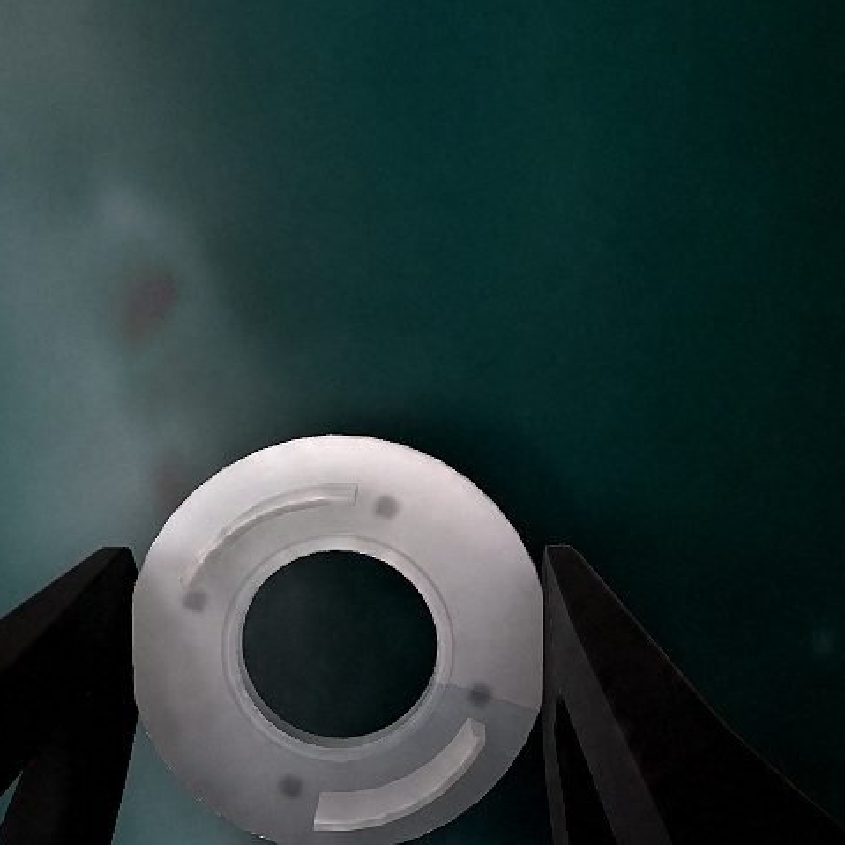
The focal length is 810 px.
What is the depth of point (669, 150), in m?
0.103
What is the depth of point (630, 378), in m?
0.106
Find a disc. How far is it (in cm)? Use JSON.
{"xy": [191, 727], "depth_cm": 8.8}
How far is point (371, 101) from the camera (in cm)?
10.2
